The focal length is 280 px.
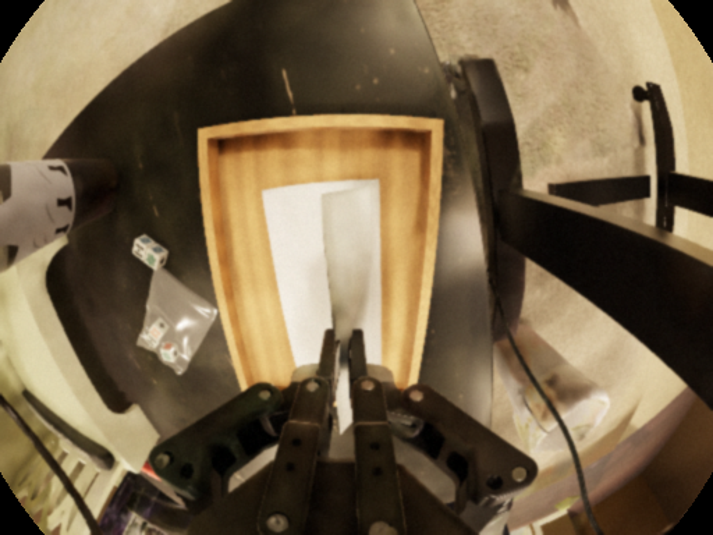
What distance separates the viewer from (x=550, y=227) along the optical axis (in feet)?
1.028

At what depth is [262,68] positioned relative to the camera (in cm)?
17.0

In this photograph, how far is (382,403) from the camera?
9.3cm

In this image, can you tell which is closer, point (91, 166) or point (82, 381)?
point (91, 166)

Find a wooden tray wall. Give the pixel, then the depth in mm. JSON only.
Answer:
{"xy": [220, 130], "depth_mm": 164}

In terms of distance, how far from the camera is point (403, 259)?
217 mm

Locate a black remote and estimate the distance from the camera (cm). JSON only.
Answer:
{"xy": [100, 454], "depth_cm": 21.6}

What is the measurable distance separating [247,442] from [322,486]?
0.049 metres

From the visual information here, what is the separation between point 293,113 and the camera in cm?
18.4

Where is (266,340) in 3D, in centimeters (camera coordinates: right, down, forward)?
(-8.2, 6.7, 24.5)

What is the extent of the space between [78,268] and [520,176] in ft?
2.285

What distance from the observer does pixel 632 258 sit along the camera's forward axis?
0.173 m

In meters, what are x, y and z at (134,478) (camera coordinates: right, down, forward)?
(-1.221, 1.160, 0.896)

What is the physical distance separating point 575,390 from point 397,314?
18.83 inches

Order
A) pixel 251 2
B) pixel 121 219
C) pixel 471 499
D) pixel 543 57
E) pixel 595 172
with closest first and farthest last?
pixel 471 499 → pixel 251 2 → pixel 121 219 → pixel 543 57 → pixel 595 172

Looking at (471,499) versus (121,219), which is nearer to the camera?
(471,499)

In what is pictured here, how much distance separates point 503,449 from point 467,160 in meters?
0.194

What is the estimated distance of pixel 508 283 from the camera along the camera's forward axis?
515mm

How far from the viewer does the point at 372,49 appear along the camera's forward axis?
166 mm

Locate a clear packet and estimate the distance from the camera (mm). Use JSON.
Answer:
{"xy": [173, 329], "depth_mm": 232}
